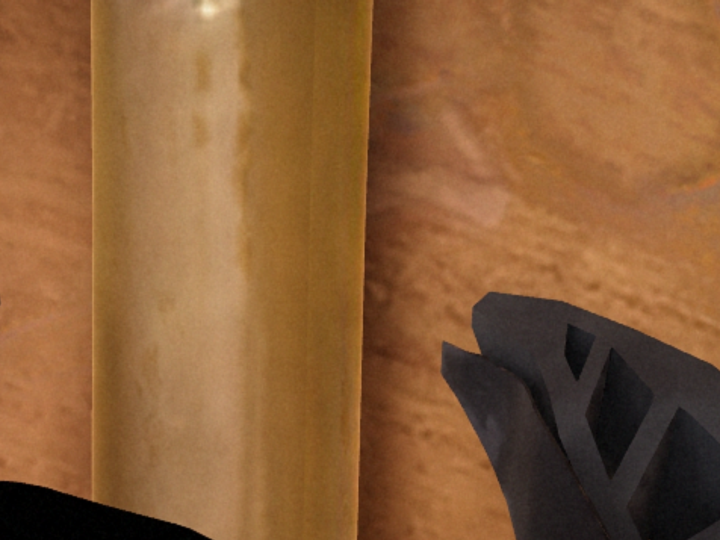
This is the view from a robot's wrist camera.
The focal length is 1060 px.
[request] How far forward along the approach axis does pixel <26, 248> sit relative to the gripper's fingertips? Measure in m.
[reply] about 0.046m
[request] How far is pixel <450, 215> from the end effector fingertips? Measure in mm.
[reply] about 63mm
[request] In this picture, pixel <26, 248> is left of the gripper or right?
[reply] left
